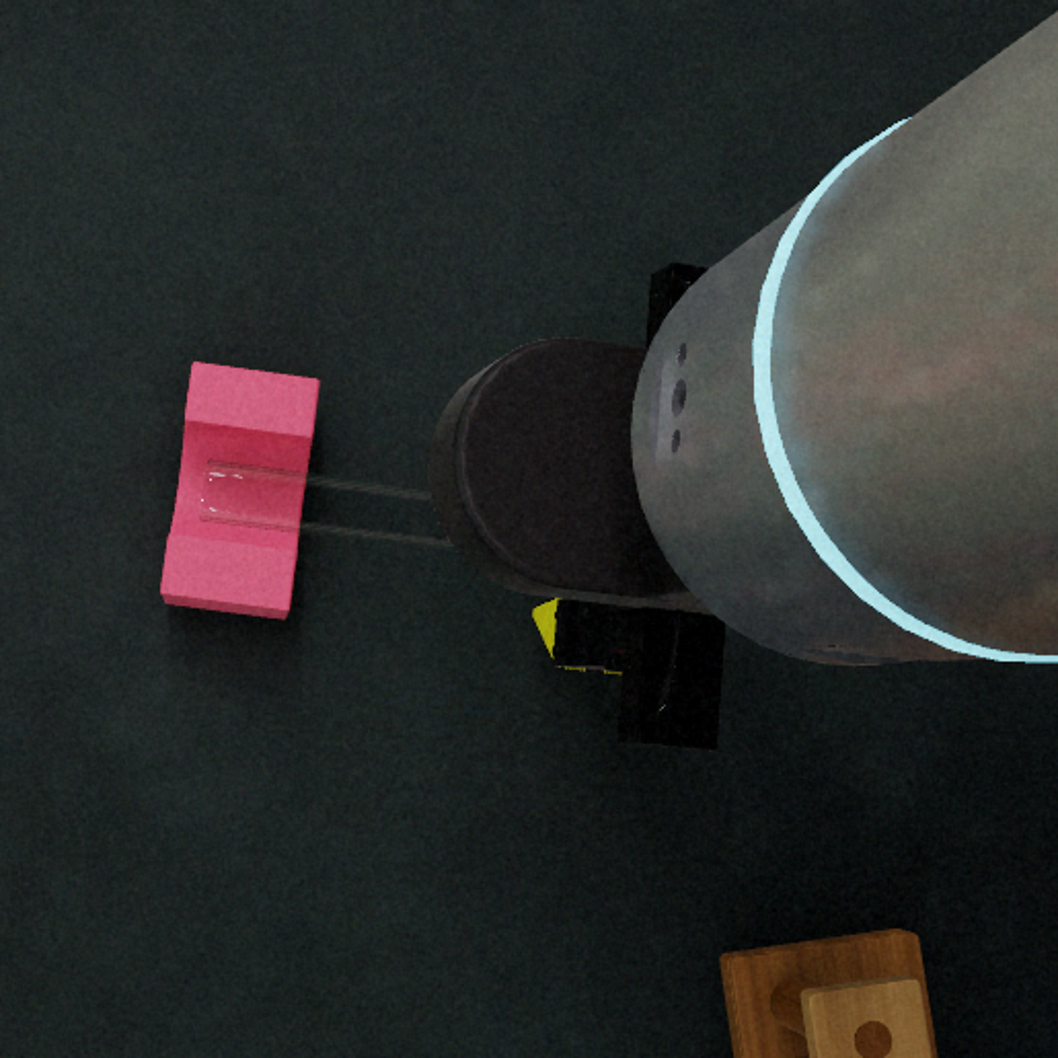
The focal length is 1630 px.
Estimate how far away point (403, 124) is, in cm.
58.6
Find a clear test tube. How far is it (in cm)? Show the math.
Pixel: (354, 520)
Edge pixels: (326, 536), (334, 476)
Span in pixels = √((334 - 326)² + (536 - 476)²) = 61 px
True span ≈ 2.0 cm
Distance = focal length · true span / span in pixels = 1630 · 2.0 / 61 = 53.4 cm
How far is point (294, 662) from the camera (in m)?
0.565
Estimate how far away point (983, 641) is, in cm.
27.9
